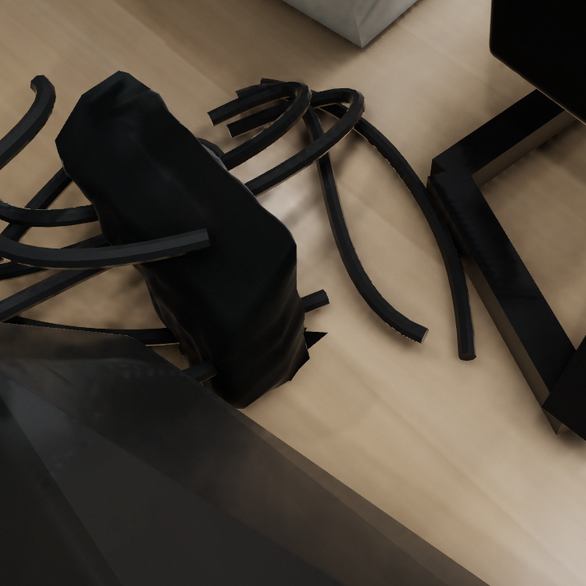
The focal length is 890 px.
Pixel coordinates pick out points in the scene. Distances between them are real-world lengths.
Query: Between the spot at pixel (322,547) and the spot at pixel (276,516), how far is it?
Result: Approximately 7 mm.
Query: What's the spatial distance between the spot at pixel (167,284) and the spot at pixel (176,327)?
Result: Approximately 16 mm.
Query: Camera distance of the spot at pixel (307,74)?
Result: Approximately 225 mm.
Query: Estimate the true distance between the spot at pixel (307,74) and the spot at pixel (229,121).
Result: Approximately 25 mm.
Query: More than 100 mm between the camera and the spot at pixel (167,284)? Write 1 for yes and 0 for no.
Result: 1
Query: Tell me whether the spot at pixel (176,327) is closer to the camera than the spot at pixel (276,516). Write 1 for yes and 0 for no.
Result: 0
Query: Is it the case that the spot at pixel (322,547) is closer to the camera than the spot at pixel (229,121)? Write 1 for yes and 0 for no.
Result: 1
